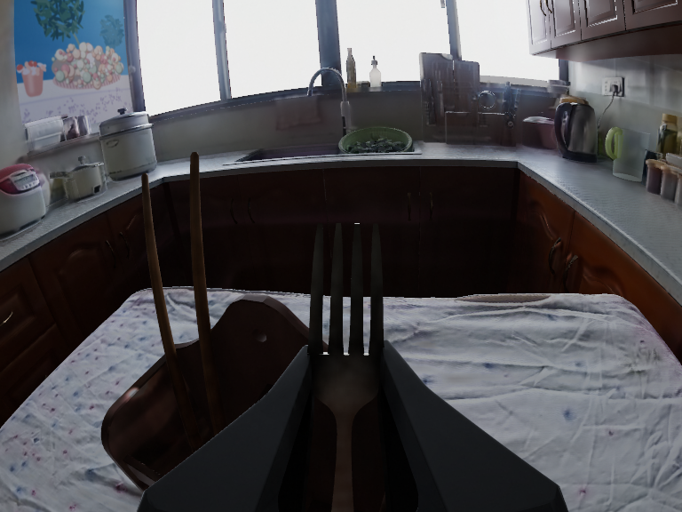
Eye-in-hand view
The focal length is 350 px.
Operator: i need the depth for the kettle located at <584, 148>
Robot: 107.5 cm
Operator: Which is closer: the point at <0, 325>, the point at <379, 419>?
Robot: the point at <379, 419>
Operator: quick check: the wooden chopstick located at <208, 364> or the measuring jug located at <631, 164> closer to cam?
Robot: the wooden chopstick
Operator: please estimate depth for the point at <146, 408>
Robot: 15.4 cm
